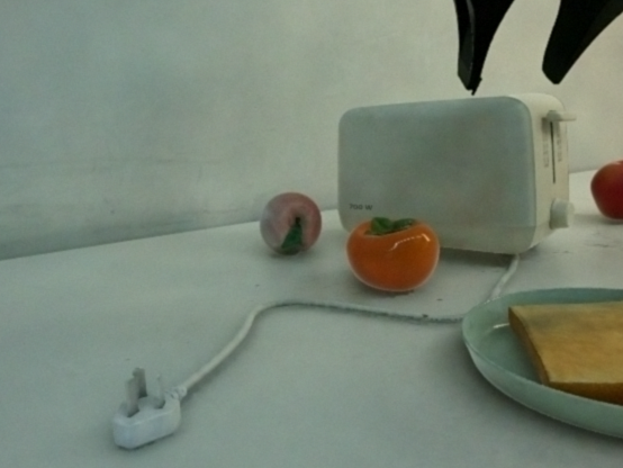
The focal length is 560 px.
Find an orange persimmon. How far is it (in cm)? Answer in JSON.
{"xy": [371, 253], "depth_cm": 49.1}
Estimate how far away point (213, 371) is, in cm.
38.3
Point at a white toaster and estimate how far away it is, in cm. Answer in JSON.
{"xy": [518, 178], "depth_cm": 52.7}
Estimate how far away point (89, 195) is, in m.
0.813
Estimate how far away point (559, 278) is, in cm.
51.2
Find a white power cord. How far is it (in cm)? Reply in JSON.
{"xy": [132, 428], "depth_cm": 29.4}
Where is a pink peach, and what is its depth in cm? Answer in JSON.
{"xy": [283, 235], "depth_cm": 64.8}
